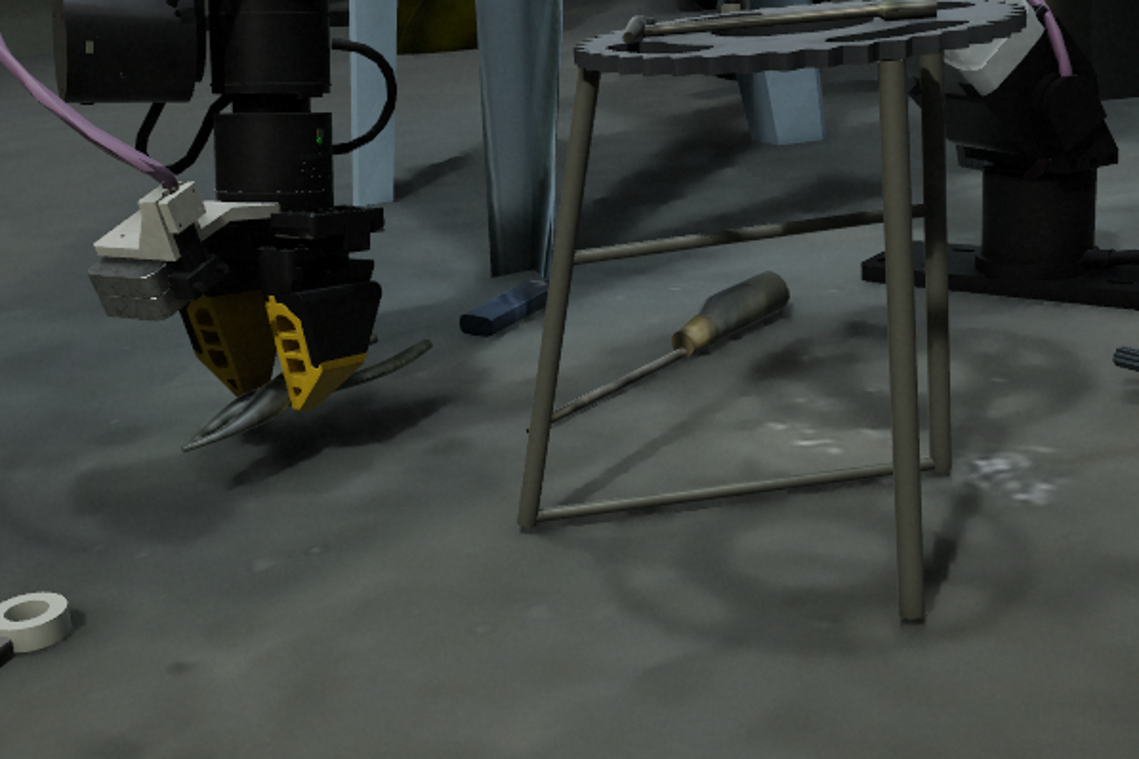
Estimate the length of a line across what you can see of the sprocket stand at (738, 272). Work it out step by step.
Real span ≈ 17.0 cm
Endpoints: (555, 242), (947, 308)
Apparent span = √((947 − 555)² + (308 − 242)²) = 398 px
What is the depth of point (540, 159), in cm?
101.9
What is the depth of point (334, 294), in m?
0.692
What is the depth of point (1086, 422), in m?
0.676
